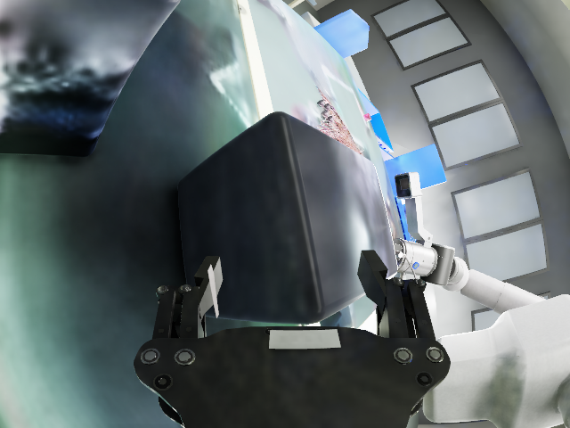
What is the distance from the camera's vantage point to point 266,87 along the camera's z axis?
453 mm

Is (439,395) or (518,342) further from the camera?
(439,395)

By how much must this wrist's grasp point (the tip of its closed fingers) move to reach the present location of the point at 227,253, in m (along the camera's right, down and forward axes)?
(-0.047, 0.004, 0.064)

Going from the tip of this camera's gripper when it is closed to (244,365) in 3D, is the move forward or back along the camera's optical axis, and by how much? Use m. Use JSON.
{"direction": "back", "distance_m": 0.068}

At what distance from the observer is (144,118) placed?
0.244 metres

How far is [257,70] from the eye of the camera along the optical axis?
445 millimetres

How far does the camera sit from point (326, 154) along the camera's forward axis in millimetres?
196

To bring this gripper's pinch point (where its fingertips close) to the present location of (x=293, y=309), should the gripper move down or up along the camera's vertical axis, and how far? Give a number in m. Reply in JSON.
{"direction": "down", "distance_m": 0.032}

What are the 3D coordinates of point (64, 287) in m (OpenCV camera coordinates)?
(-0.183, 0.061, 0.145)

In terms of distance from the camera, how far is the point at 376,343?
6.3 centimetres

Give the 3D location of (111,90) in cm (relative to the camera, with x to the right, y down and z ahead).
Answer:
(-10.8, -7.7, 11.7)

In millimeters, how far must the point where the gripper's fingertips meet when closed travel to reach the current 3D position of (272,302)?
46

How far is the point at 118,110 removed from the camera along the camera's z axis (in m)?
0.218

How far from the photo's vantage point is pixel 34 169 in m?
0.139

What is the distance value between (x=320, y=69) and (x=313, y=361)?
2.934 feet

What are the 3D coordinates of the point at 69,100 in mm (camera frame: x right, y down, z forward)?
(-136, -72, 105)

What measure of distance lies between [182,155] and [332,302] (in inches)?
9.27

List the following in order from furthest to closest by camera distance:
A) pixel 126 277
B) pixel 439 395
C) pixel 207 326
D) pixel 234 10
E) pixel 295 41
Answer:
pixel 295 41
pixel 234 10
pixel 439 395
pixel 207 326
pixel 126 277

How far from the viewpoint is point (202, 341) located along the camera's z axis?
0.206 feet

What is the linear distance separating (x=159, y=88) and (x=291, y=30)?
2.110 feet

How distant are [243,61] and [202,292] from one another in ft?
1.542

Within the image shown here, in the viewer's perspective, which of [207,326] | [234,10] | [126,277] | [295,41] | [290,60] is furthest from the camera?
[295,41]

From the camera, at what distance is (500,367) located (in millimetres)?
252

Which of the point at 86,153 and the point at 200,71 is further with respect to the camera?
the point at 200,71

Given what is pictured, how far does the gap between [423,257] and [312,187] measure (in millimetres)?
318

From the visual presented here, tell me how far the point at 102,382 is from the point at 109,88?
0.755ft

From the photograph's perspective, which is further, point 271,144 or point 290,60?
point 290,60
